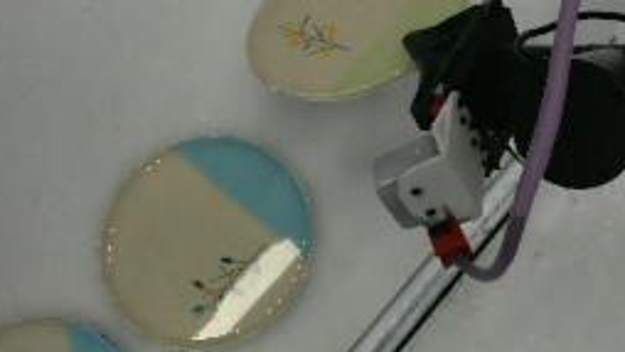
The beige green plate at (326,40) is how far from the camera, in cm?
About 44.9 cm
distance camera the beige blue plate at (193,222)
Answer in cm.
About 56.9 cm
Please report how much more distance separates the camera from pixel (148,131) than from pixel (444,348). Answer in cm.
About 9.6 cm
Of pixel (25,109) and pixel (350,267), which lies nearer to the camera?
Pixel (350,267)
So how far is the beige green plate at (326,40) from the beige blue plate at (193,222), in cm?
About 23.9 cm
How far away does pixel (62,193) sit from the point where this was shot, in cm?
About 61.2 cm
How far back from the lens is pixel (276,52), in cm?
About 46.8 cm
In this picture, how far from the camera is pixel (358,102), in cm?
About 56.1 cm
